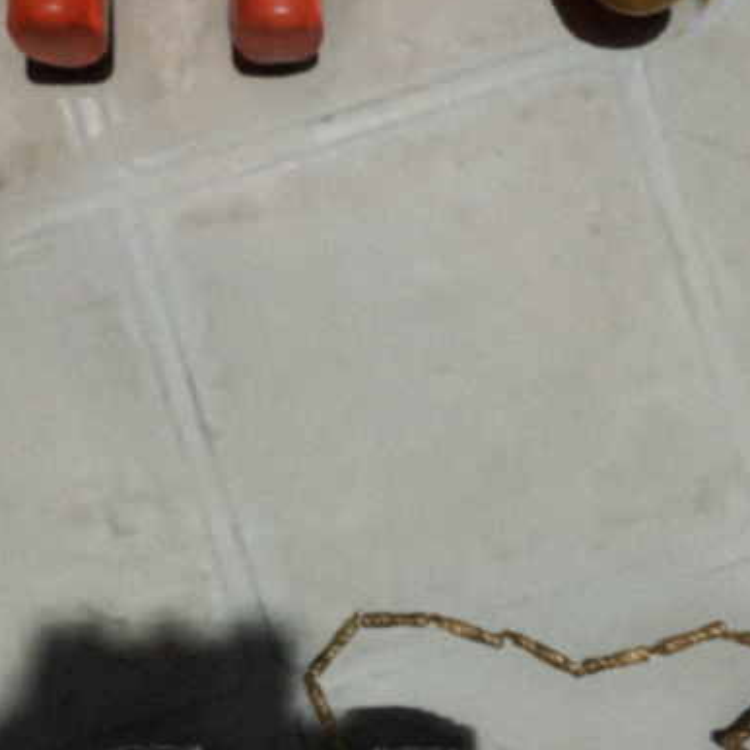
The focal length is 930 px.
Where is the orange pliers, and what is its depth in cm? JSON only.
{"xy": [72, 2], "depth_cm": 14.4}
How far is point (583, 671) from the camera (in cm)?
16.2
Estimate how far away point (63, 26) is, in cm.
14.5
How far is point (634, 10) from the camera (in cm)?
15.2
